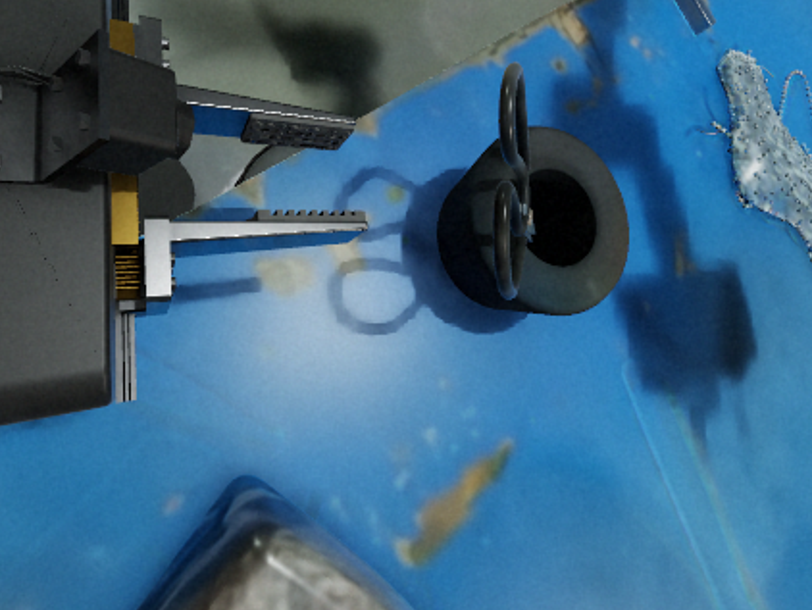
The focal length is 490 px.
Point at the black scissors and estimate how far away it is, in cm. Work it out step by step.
Pixel: (512, 116)
Edges: (513, 63), (513, 297)
Apparent size = 297 - 63 = 234 px
Actual size ≈ 9.8 cm
Distance from the camera = focal length · actual size / apparent size = 490 · 9.8 / 234 = 20.5 cm
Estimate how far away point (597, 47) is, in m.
0.46
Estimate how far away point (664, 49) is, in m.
0.51
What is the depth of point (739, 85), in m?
0.53
